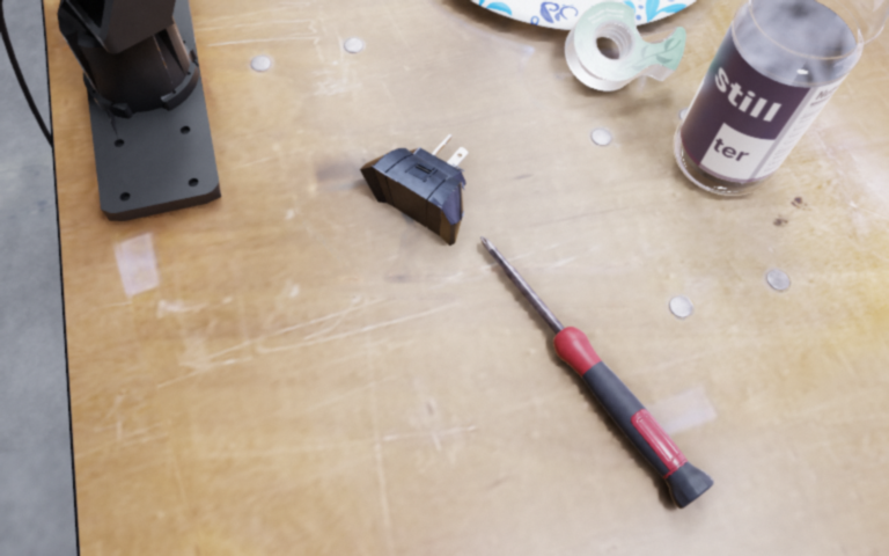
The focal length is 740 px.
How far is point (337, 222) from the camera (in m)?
0.451
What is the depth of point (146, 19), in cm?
40.1
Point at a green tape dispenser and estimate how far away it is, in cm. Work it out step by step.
Position in the image: (629, 39)
Opposite edges: (570, 30), (673, 72)
Size in the image = √((673 - 570)² + (72 - 30)²) = 111 px
Actual size ≈ 7.3 cm
Distance from the camera = focal length · actual size / size in the image = 740 · 7.3 / 111 = 48.7 cm
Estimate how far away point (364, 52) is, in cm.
51.1
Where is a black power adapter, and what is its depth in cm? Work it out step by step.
Position in the image: (389, 181)
Opposite edges: (403, 212), (451, 135)
Size in the image = √((451 - 403)² + (212 - 135)²) = 91 px
Actual size ≈ 5.8 cm
Distance from the camera = focal length · actual size / size in the image = 740 · 5.8 / 91 = 47.2 cm
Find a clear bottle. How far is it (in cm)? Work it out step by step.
Position in the image: (783, 82)
Opposite edges: (722, 40), (819, 112)
Size in the image = √((819 - 722)² + (112 - 40)²) = 121 px
Actual size ≈ 6.4 cm
Distance from the camera = focal length · actual size / size in the image = 740 · 6.4 / 121 = 39.1 cm
